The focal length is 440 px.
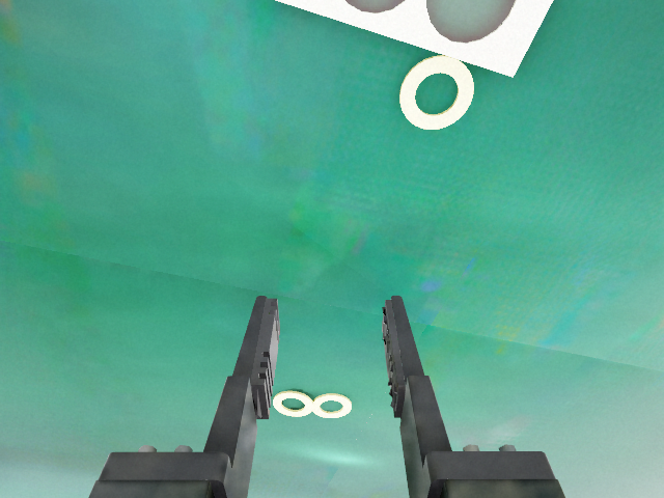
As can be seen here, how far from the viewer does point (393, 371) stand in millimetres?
130

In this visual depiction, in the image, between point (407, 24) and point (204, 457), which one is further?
point (407, 24)

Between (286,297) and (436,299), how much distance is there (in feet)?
0.23

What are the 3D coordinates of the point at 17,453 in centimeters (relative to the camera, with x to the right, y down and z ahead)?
(-20.9, 13.6, 29.4)

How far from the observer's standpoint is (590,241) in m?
0.18

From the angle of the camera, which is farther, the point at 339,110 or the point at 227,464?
the point at 339,110

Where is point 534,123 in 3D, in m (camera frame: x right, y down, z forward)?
(0.069, -0.043, 0.152)

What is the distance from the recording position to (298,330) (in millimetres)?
220

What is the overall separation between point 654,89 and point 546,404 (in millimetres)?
186

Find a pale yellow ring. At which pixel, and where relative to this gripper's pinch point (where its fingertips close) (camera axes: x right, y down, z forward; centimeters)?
(308,408), offset (-1.2, 6.9, 9.9)

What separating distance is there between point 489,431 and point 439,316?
4.65 inches

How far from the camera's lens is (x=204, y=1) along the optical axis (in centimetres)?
12.8

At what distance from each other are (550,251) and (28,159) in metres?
0.20

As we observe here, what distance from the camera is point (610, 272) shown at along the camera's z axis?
7.64 inches

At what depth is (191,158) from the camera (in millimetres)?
159

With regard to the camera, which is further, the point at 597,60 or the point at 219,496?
the point at 597,60

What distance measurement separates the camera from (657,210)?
6.84 inches

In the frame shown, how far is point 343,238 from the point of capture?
0.595 ft
